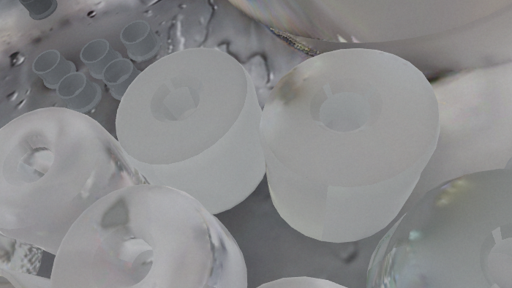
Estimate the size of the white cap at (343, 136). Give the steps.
Actual size ≈ 7.2 cm
Edges: (294, 228), (389, 53)
Size in pixels = √((389 - 294)² + (228 - 53)²) = 199 px
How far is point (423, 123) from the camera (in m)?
0.094
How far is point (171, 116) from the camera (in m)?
0.134
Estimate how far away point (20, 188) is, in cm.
12.0
